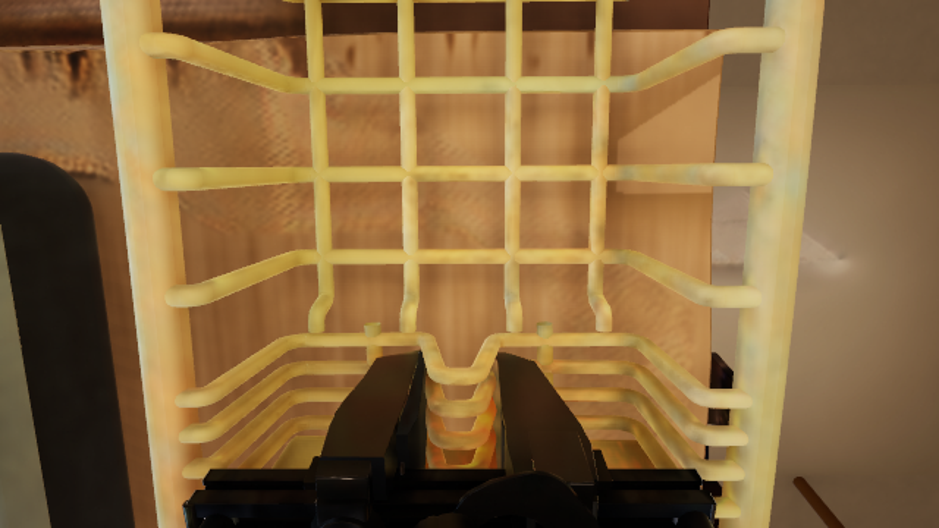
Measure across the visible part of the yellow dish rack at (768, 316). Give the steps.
Actual size ~ 13.0 cm
Edges: (129, 264), (797, 264)
Size in the image = 797 - 129 = 668 px
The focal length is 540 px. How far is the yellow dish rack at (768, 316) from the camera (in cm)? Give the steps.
Depth = focal length * actual size / size in the image = 540 * 13.0 / 668 = 10.5 cm
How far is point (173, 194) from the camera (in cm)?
10.9
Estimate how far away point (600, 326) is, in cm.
14.9
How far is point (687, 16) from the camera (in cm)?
17.4
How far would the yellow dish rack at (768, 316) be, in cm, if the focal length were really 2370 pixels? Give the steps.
Depth = focal length * actual size / size in the image = 2370 * 13.0 / 668 = 46.1 cm
